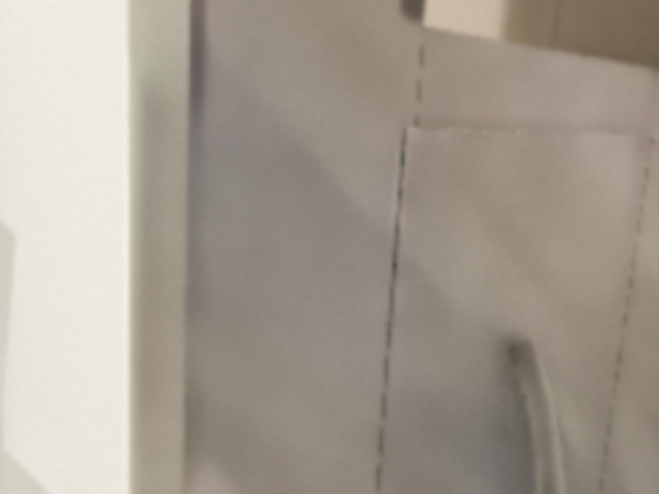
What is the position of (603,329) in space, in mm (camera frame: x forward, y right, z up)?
(335, 112, -34)

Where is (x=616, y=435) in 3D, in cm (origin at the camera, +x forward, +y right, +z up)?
(36.0, 12.8, -8.4)

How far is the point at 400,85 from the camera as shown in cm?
23.9

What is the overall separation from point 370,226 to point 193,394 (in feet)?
0.224

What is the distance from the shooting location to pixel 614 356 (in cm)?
34.5

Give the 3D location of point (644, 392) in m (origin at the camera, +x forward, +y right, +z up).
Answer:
(0.369, 0.144, -0.066)

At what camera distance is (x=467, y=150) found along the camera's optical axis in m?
0.261

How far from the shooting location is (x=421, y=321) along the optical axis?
0.860ft

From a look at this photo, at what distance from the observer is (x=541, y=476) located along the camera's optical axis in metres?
0.290

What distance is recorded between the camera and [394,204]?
0.809 ft

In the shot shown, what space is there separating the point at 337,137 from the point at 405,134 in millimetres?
25

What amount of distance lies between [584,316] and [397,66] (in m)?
0.141

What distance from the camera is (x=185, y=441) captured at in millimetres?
213

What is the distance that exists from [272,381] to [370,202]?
0.057m

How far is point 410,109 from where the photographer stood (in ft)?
0.801

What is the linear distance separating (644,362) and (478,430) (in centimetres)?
11.4

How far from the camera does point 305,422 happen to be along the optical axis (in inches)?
9.41
